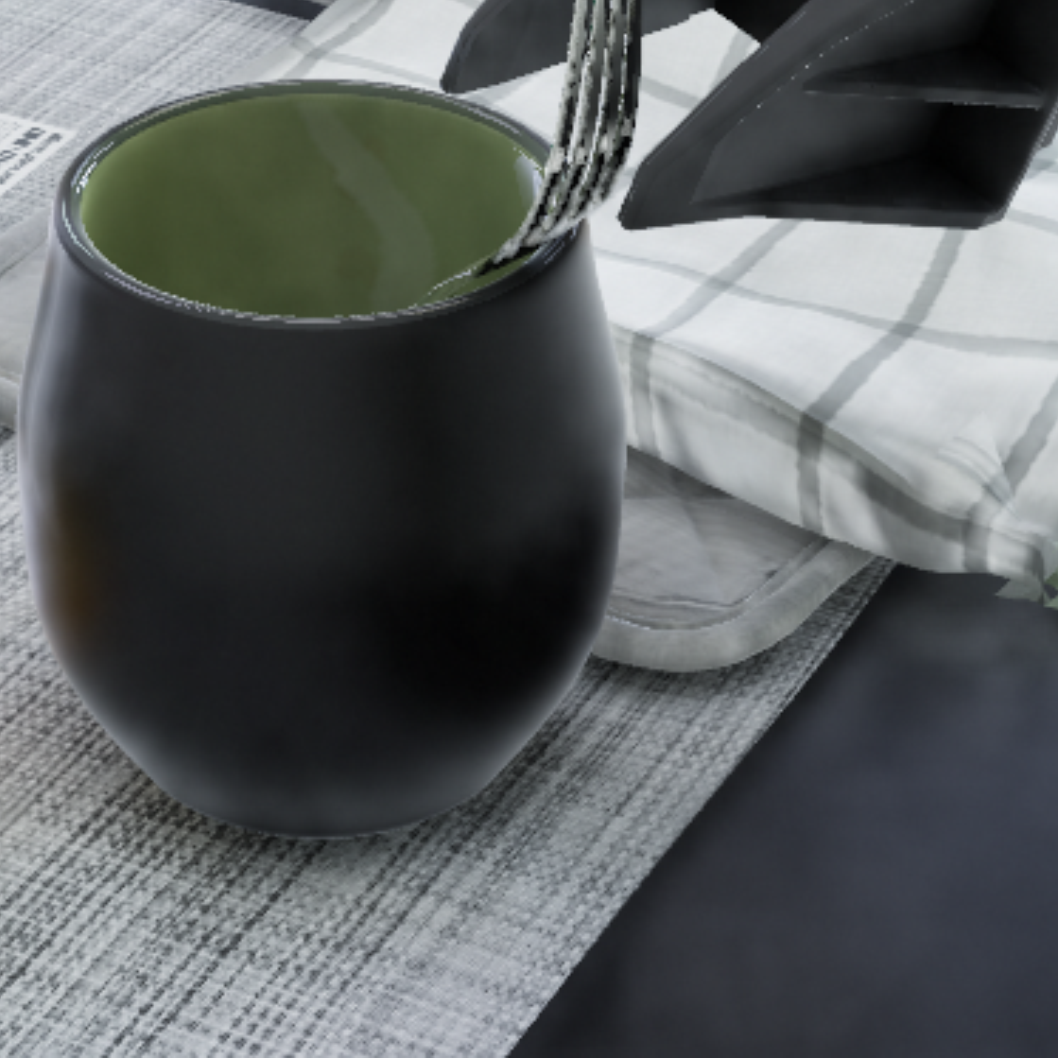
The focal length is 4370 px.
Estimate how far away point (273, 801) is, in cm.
73.9
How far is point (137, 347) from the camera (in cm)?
70.2
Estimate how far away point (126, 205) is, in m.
0.757
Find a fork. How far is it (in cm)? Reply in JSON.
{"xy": [611, 140], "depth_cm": 68.0}
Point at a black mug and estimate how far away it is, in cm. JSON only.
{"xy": [299, 472], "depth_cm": 69.9}
